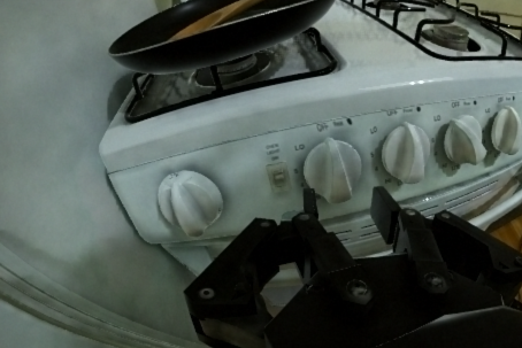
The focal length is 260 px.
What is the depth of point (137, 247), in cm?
30.7
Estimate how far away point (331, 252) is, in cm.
9.1
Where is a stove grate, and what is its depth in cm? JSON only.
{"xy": [286, 78], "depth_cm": 22.4}
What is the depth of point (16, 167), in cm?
13.2
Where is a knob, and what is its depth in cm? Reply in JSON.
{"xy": [320, 170], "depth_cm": 21.7}
